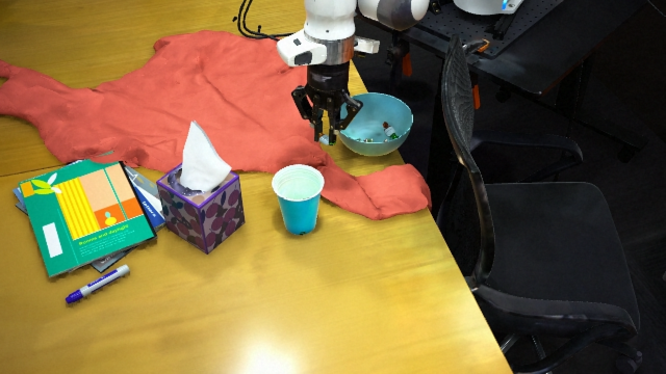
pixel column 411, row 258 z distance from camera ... 4.8 feet
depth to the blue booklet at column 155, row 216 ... 5.0 feet
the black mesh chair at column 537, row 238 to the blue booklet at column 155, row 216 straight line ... 3.0 feet
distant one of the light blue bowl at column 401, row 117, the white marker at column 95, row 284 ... The light blue bowl
